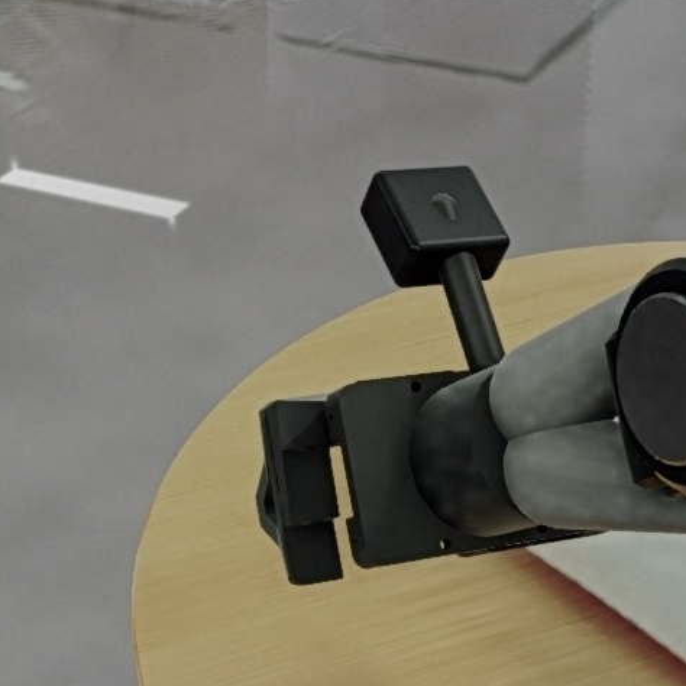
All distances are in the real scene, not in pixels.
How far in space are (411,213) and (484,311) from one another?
0.044 m

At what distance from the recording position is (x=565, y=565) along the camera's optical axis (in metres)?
0.710

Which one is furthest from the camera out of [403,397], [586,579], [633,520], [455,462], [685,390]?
[586,579]

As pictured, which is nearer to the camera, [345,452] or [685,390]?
[685,390]

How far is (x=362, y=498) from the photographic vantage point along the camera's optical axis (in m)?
0.543

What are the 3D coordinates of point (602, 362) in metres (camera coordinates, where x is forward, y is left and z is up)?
(0.495, -0.081, -0.006)

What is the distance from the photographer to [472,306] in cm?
55.5

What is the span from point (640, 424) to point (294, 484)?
0.164m

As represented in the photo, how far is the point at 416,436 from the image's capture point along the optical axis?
0.551 metres

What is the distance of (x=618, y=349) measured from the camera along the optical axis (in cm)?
43.6

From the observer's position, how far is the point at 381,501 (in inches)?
21.49

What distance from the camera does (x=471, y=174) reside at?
0.587 m

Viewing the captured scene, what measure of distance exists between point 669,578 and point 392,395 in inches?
8.40

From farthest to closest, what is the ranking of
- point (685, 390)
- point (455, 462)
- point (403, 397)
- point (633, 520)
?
point (403, 397) → point (455, 462) → point (633, 520) → point (685, 390)

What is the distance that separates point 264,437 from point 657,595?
0.732 feet

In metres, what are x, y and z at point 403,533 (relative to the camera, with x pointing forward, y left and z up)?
(0.546, -0.021, -0.067)

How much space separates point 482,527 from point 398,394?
56mm

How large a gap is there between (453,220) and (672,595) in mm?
227

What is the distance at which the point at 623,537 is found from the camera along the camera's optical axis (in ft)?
2.390

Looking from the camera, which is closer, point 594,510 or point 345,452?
point 594,510

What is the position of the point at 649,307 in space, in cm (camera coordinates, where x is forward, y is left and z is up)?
(42.2, -8.2, 0.9)

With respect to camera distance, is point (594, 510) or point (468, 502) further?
point (468, 502)

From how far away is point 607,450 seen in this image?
1.620 ft
